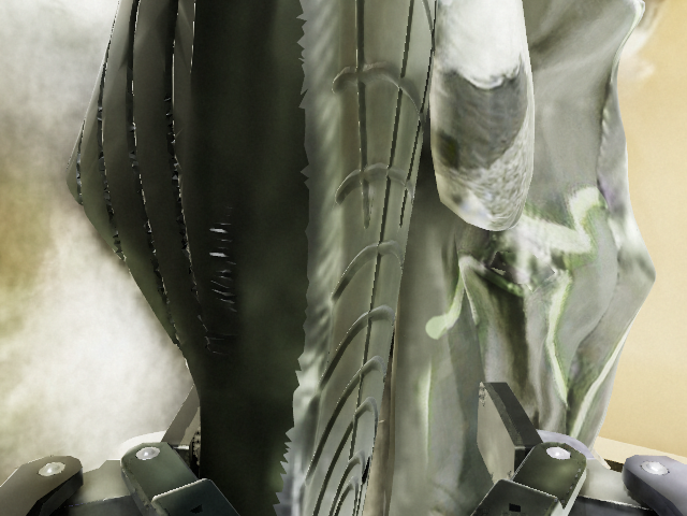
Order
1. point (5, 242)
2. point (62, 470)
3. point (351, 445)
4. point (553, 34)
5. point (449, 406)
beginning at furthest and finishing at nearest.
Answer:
point (553, 34) > point (449, 406) > point (351, 445) > point (5, 242) > point (62, 470)

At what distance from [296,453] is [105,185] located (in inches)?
3.17

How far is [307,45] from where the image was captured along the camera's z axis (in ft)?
0.367

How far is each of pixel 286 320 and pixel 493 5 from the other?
5.27 inches

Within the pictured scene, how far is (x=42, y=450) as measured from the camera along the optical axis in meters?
0.154

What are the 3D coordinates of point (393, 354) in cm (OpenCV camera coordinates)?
(2.2, 4.2, 25.0)

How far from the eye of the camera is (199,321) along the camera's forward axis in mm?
136

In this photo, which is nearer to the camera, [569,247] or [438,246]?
[438,246]

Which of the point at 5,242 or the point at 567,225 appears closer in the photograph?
the point at 5,242

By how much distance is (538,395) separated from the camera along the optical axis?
29.1 cm

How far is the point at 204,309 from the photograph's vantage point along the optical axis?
134 millimetres

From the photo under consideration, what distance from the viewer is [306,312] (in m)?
0.133

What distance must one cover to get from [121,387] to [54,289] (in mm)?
34

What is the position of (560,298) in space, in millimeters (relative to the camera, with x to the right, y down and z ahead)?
(110, 20, 291)

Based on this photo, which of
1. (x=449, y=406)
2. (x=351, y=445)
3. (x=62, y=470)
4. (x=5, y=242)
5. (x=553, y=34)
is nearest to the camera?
(x=62, y=470)

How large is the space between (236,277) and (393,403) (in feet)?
0.446

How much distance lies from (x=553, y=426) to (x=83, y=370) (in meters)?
0.234

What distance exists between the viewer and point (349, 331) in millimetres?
153

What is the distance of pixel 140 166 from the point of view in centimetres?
13.5

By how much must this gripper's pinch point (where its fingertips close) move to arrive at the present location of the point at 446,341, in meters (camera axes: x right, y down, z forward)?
(0.044, -0.007, 0.074)

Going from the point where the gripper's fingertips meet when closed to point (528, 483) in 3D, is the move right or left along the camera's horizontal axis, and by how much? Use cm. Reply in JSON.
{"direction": "right", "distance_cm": 3.5}

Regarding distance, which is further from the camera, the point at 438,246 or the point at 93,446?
the point at 438,246

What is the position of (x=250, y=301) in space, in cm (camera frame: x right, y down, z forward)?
(-2.1, 1.0, 13.2)

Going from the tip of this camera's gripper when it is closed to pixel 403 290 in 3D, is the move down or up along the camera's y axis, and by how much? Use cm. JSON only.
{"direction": "up", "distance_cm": 3.1}

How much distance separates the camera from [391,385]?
9.86 inches

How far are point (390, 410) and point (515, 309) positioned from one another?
0.273 ft

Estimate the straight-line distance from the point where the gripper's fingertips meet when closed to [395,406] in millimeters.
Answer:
67
